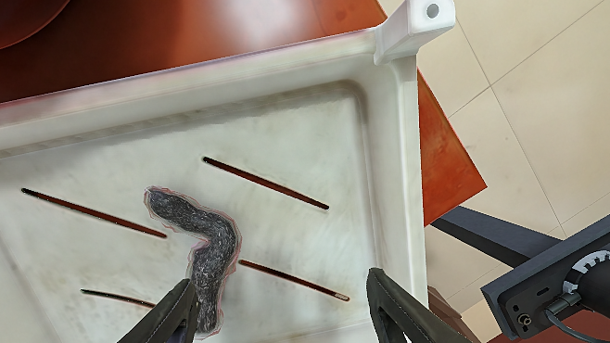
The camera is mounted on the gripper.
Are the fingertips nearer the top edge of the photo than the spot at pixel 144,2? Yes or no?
no
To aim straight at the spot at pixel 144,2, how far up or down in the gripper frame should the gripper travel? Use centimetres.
12.0 up
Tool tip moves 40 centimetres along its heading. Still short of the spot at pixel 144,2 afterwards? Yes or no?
no
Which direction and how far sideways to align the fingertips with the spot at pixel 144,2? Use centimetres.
10.5 left
